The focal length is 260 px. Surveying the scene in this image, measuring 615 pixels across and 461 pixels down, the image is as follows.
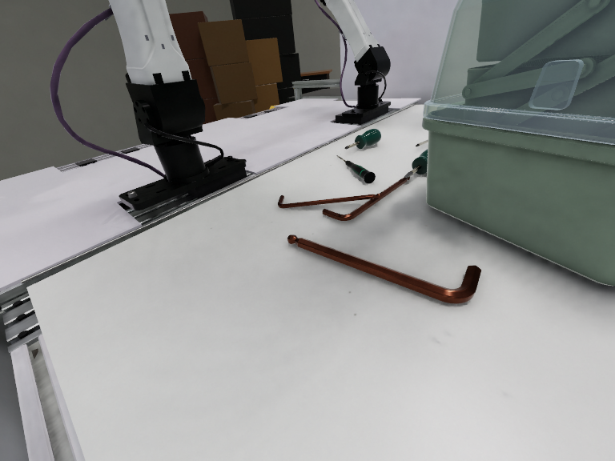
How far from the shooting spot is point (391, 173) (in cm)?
43.1

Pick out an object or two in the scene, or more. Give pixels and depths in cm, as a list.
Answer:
- dark green stubby screwdriver (369,136): 54.4 cm
- brown thick hex key (352,260): 24.2 cm
- brown thin hex key (361,197): 34.0 cm

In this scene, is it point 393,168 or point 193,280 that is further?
point 393,168

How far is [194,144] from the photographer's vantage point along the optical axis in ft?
1.31

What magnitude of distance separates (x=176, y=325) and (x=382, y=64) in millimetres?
789

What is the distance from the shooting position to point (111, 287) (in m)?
0.26

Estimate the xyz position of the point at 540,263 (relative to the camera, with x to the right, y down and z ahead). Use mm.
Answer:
(207, 30, 228)

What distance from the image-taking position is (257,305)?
8.69 inches

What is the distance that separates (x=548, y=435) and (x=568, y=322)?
8.8 centimetres

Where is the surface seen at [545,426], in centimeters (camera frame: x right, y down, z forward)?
(12.4, 10.2, 13.3)

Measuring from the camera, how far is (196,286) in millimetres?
247

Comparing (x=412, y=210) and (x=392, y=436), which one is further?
(x=412, y=210)

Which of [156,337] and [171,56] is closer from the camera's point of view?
[156,337]

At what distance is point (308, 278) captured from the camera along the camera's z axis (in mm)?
242

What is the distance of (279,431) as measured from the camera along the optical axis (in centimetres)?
14.3

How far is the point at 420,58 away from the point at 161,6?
0.91 meters

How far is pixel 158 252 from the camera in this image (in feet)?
0.99

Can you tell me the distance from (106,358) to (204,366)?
0.08m
